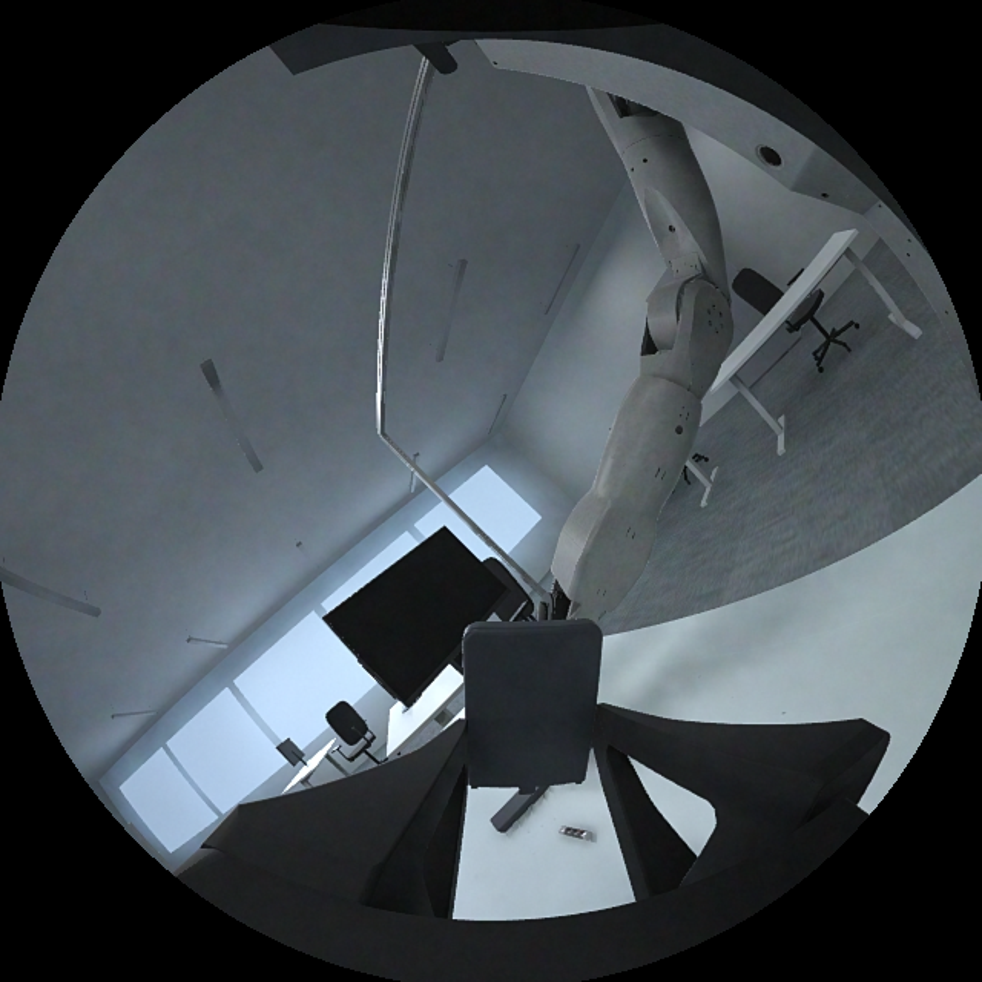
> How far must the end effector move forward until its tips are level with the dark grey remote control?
I'd say 242 millimetres.
